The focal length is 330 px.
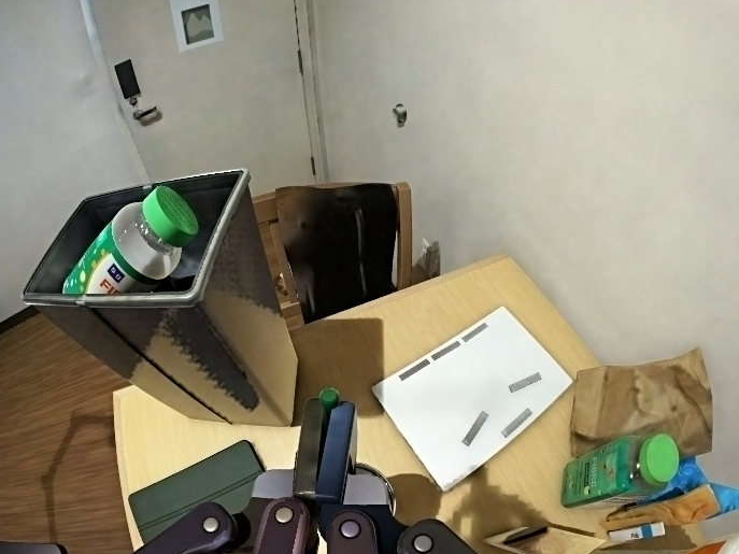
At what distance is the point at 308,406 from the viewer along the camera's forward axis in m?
0.10

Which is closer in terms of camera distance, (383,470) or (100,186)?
(383,470)

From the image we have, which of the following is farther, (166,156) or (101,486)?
(166,156)

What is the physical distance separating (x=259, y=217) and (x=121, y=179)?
1.32 metres

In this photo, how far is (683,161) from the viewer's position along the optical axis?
0.27m

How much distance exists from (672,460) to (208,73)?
1.91m

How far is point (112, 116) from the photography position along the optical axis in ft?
3.74

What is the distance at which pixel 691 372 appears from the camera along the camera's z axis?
282 mm

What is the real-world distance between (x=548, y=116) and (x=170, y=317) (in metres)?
0.60

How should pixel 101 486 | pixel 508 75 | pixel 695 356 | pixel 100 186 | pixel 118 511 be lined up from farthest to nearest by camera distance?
pixel 100 186, pixel 101 486, pixel 118 511, pixel 508 75, pixel 695 356

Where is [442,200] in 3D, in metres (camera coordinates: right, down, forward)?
(0.203, -0.213, 0.897)

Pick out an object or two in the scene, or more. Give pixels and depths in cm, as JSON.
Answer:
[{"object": "white rectangular panel", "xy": [460, 407], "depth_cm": 47.4}, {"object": "orange packet", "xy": [649, 516], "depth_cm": 23.7}, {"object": "green bottle", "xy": [614, 486], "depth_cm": 25.9}]

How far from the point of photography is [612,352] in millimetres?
482

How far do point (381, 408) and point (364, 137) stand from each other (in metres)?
1.09

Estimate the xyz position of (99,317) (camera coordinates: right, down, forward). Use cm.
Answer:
(-22.0, 3.1, 20.8)

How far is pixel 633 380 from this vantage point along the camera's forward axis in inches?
14.51

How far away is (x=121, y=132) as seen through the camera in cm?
121.0

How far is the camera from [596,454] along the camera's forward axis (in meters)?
0.32
